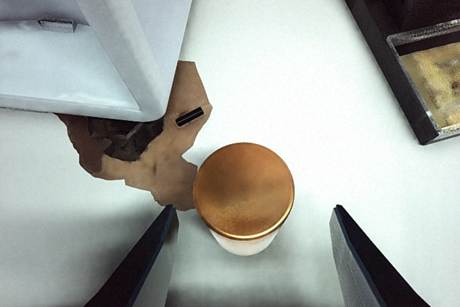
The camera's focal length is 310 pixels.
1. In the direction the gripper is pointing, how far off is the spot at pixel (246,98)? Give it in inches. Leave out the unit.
3.4
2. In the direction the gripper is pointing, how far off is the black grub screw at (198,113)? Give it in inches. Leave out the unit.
2.9
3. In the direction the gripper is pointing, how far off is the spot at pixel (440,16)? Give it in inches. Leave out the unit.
4.6
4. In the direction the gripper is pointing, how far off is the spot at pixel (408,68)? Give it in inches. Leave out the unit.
3.6
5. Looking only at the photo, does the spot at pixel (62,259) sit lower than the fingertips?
yes
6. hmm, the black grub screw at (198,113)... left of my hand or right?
left
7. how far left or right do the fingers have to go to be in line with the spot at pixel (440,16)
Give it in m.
right: 0.110
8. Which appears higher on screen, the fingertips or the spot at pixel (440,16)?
the spot at pixel (440,16)
